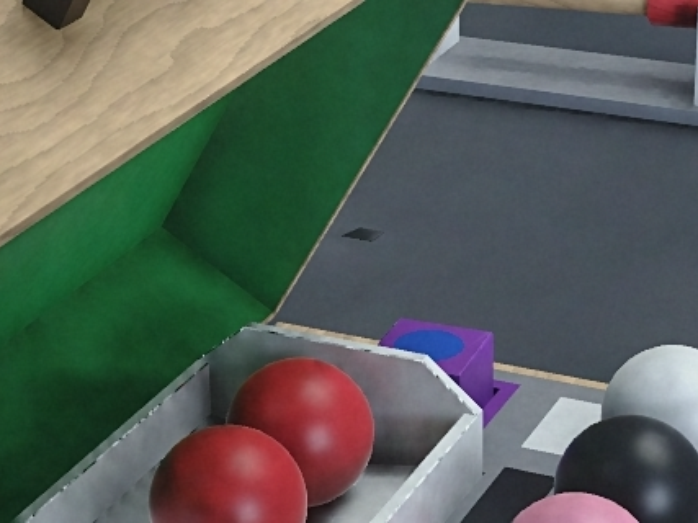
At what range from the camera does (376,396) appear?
17.58 inches

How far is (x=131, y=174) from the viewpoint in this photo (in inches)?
18.09

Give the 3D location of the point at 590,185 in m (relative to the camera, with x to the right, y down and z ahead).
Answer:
(0.076, -0.024, 0.686)

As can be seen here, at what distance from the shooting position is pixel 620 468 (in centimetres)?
41.2

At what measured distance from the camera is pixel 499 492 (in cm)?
44.0

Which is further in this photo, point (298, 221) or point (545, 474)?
point (298, 221)

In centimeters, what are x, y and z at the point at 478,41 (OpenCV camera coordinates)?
(4.7, -8.0, 79.5)

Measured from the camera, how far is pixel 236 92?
0.490 metres

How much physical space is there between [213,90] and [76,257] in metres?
0.146

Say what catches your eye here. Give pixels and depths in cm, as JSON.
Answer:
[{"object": "holder", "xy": [661, 90], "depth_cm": 74.4}]

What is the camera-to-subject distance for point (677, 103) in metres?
0.732

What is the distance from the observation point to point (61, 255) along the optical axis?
0.454 m

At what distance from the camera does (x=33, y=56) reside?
0.312 m

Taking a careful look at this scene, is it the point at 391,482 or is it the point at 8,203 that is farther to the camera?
the point at 391,482

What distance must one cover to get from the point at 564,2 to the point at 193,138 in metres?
0.292

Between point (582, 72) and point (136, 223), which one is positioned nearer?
point (136, 223)

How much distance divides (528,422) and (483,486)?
0.029 metres

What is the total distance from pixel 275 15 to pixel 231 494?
0.096 m
